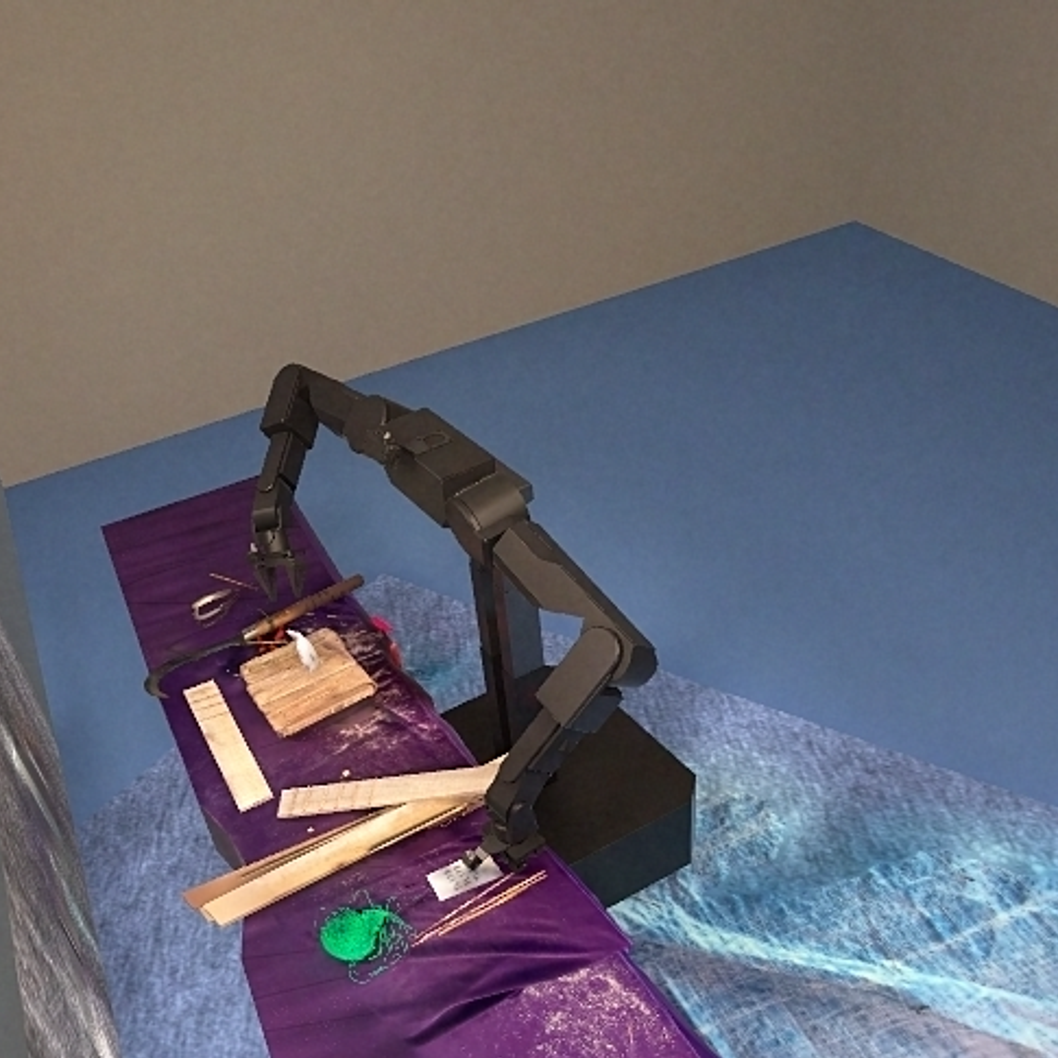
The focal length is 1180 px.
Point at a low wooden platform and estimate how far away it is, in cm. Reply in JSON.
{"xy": [289, 681], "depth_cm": 250.5}
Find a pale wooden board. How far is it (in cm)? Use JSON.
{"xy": [321, 795], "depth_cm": 231.3}
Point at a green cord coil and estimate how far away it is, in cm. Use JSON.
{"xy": [347, 932], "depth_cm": 203.2}
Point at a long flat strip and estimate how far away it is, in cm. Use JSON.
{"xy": [197, 897], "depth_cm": 218.0}
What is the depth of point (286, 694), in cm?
248.2
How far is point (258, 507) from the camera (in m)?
2.490
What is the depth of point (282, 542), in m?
2.488
